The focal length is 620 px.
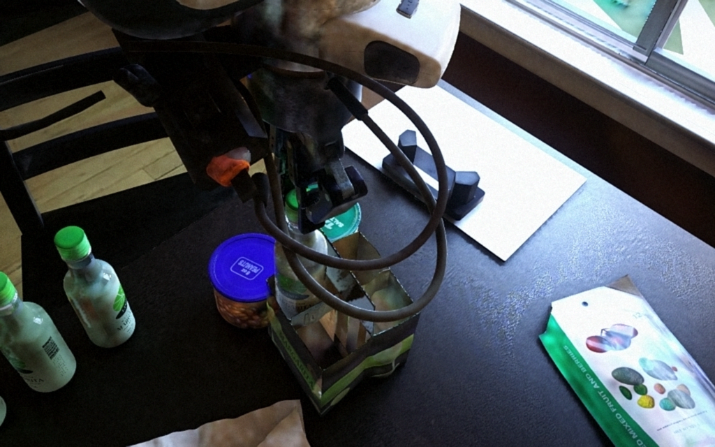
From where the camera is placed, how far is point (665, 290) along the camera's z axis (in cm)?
75.5

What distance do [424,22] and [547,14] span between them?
1329 mm

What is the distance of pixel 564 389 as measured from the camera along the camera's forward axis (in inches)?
26.12

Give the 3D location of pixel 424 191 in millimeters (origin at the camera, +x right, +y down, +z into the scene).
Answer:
(35, -17, 328)

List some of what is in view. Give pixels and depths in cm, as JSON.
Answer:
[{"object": "green capped bottle", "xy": [114, 316], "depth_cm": 62.0}]

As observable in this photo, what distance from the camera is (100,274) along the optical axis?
58.7 cm

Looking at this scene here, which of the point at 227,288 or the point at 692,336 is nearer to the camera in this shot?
the point at 227,288

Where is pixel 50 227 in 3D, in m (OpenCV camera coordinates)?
(-0.545, 0.007, 1.106)

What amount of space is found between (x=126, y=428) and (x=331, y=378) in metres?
0.213

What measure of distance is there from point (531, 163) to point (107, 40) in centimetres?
182.7

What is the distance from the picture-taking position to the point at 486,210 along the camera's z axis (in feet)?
2.652

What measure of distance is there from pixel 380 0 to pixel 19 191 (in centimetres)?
91.2

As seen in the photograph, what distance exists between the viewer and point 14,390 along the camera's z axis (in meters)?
0.621

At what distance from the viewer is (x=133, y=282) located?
0.709 metres

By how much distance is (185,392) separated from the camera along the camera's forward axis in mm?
632

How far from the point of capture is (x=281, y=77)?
356 millimetres

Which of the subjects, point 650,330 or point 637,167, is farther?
point 637,167

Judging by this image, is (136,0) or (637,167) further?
(637,167)
